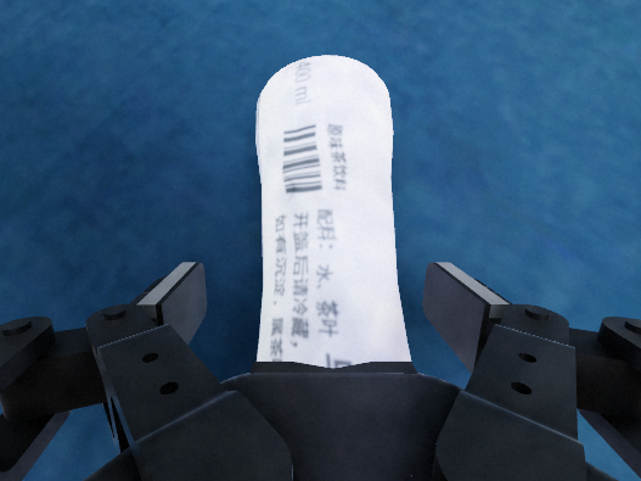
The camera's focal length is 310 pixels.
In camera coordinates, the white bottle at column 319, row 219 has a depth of eleven centimetres.
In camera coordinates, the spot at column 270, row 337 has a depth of eleven centimetres.
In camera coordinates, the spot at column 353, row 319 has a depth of ten centimetres.
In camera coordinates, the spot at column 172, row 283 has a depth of nine centimetres.
